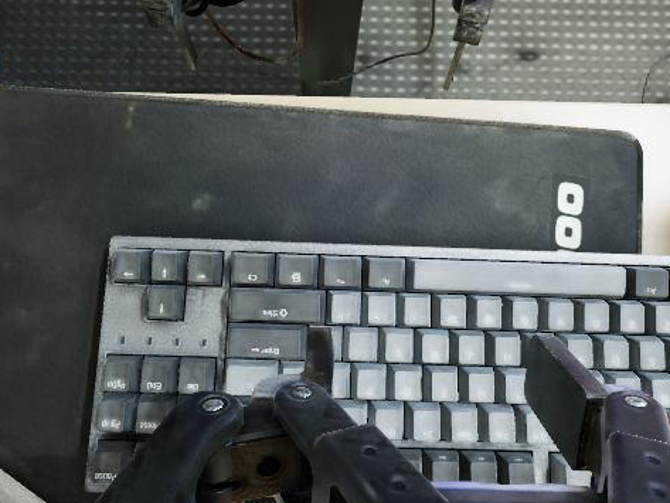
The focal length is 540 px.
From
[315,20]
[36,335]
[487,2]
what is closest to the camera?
[36,335]

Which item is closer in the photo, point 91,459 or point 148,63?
point 91,459

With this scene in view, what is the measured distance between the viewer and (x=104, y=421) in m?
0.27

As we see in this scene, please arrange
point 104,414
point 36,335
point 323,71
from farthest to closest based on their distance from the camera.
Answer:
point 323,71 → point 36,335 → point 104,414

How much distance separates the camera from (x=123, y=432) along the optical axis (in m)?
0.28

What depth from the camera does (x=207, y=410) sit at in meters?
0.11

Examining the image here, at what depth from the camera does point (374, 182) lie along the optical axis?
1.043 feet

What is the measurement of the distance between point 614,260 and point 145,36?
3.589 feet

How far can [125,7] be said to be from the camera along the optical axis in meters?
1.13

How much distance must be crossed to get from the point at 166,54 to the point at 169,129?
910mm

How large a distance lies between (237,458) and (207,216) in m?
0.22

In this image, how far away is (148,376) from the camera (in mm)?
273

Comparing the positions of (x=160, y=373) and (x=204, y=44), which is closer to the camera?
(x=160, y=373)

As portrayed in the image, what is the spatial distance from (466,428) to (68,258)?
0.785 feet

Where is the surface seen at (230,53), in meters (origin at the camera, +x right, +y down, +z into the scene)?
(-0.220, -0.416, 1.126)

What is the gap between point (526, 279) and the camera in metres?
0.28

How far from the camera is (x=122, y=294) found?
0.29 m

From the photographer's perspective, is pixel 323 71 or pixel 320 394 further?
pixel 323 71

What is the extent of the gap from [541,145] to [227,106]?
0.621 ft

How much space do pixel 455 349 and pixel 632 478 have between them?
0.646 ft

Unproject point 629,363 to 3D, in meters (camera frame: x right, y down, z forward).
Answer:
(0.157, 0.060, 0.288)

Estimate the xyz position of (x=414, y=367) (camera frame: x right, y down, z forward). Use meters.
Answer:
(0.042, 0.061, 0.282)

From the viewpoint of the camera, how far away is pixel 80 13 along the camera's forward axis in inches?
44.36
